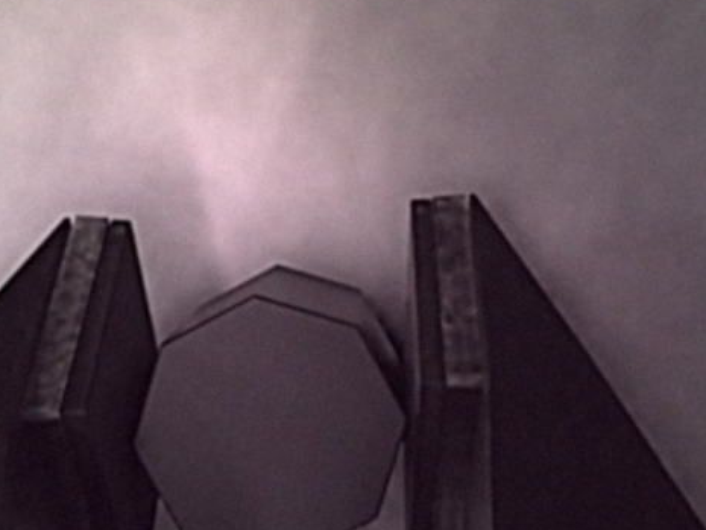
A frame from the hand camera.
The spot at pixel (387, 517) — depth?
130 millimetres
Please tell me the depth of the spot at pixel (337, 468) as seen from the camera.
103 millimetres
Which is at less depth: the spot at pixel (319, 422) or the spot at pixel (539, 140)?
the spot at pixel (319, 422)
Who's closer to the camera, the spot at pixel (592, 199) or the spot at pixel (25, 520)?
the spot at pixel (25, 520)
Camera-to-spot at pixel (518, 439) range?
89 millimetres
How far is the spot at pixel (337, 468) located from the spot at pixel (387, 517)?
28 millimetres
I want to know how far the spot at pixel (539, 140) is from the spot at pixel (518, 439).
44 millimetres
